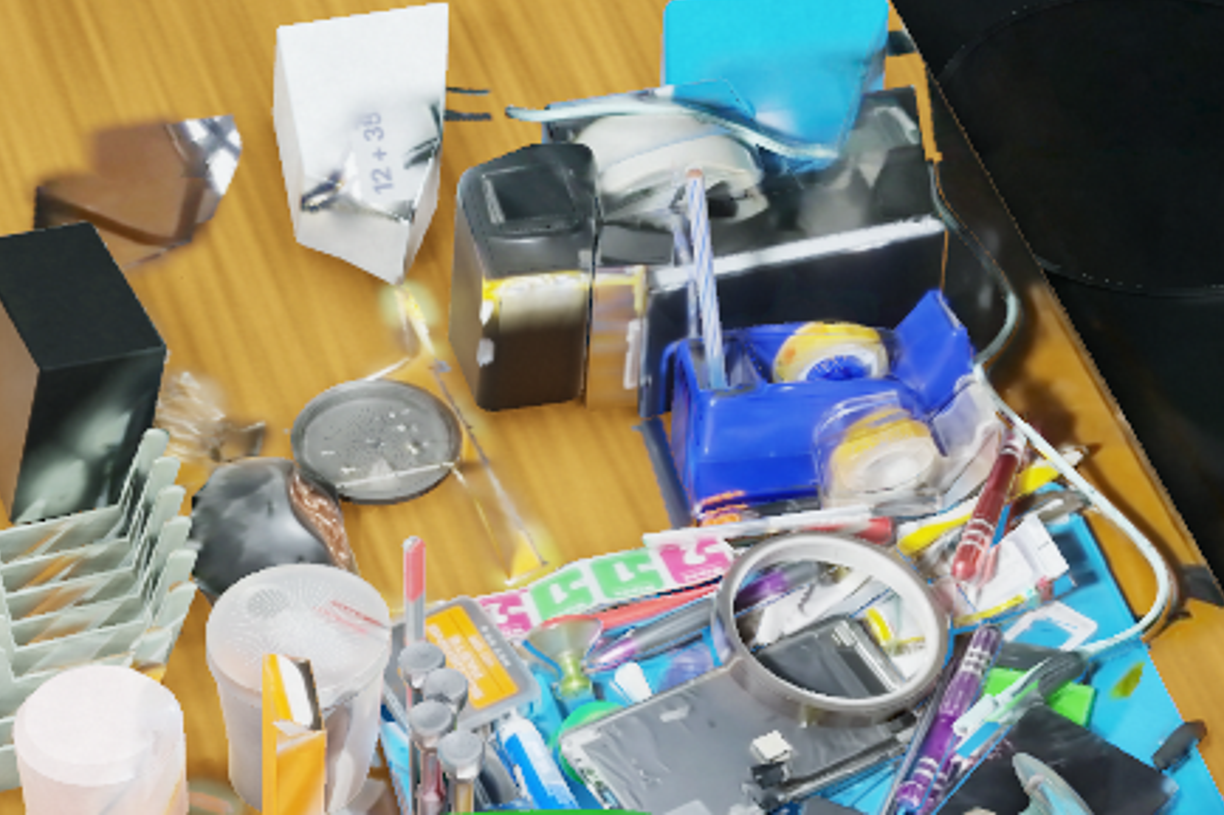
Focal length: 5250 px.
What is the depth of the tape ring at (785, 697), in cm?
198.5
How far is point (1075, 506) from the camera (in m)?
2.07
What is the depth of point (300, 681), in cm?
185.8
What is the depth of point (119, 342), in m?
1.98
